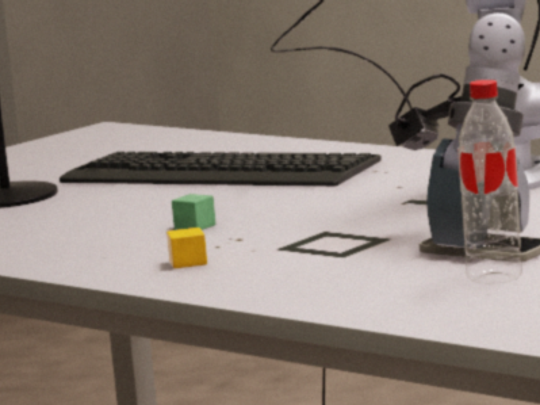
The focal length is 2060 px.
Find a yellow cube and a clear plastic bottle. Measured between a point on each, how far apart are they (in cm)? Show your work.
Yellow cube: pixel (194, 247), depth: about 248.8 cm
Clear plastic bottle: pixel (498, 159), depth: about 227.4 cm
Gap in the image plane: about 36.7 cm
Depth gap = 248.8 - 227.4 = 21.4 cm
Total distance = sqrt(gap in the image plane^2 + depth gap^2) = sqrt(36.7^2 + 21.4^2) = 42.5 cm
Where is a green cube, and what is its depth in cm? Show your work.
Position in the image: (190, 203)
Edges: (172, 211), (215, 211)
Size in the image = 215 - 172 = 43 px
Real size: about 5.6 cm
Distance from the camera = focal length * real size / size in the image = 2060 * 5.6 / 43 = 268.3 cm
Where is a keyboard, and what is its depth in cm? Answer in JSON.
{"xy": [144, 167], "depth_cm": 304.5}
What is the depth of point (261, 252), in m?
2.54
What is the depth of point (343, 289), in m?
2.34
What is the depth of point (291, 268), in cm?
245.2
